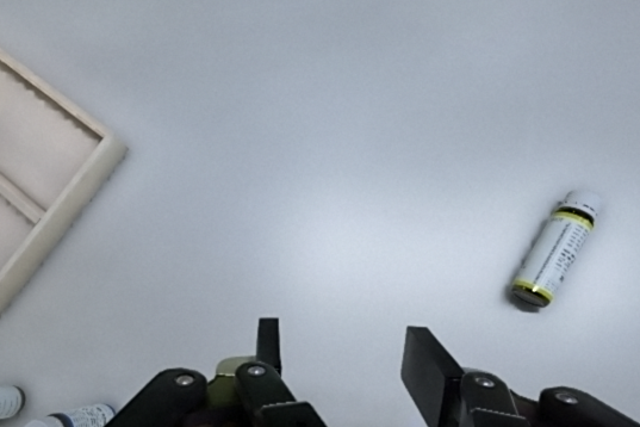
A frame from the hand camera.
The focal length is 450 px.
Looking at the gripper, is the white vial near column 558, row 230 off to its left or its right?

right

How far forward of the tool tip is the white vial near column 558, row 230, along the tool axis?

5.1 inches

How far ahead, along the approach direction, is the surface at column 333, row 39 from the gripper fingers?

9.8 inches

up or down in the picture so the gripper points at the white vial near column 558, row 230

up

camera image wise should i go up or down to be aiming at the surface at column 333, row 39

up

